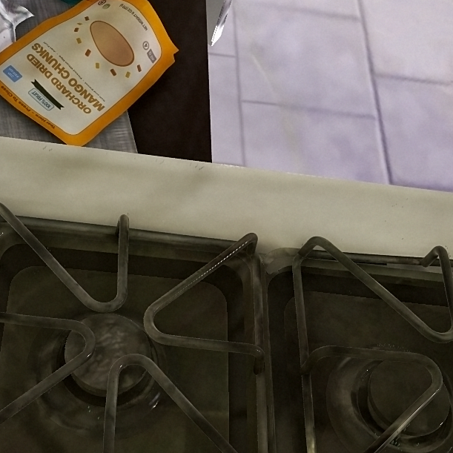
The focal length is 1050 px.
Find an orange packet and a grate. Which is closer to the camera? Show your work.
Orange packet: pixel (106, 77), depth ≈ 112.0 cm
Grate: pixel (308, 252), depth ≈ 82.2 cm
Compare the depths: 82.2 < 112.0
Answer: grate
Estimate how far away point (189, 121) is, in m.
1.130
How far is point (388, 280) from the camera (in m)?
0.850
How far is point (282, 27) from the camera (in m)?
2.361
